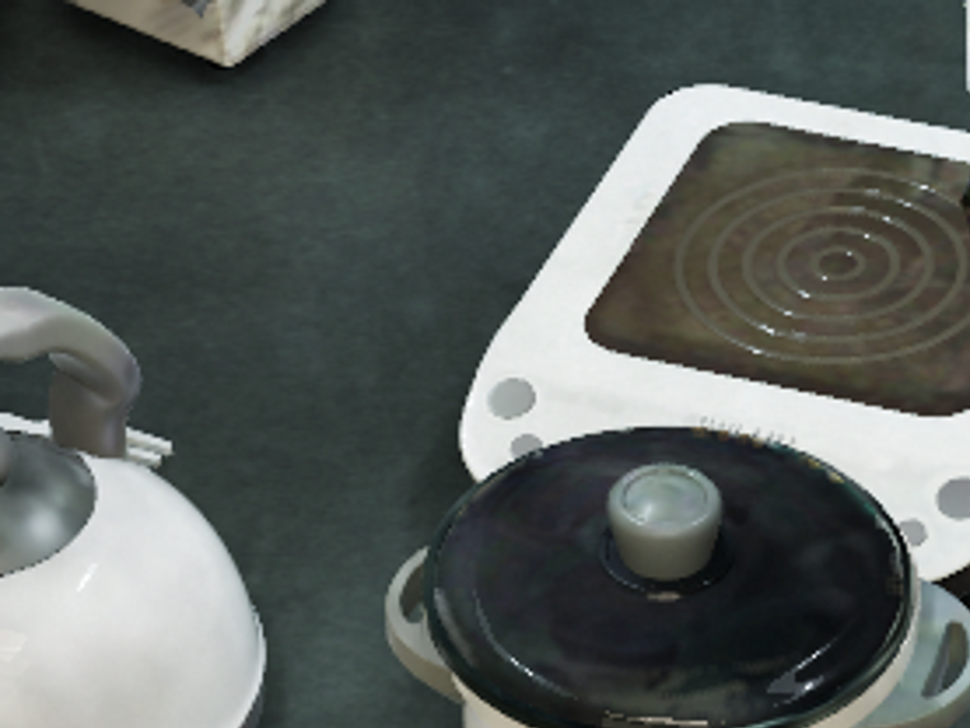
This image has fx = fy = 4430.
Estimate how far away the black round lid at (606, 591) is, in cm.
106.9
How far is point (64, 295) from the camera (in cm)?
126.6
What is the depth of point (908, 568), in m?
1.073
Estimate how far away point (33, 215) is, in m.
1.295
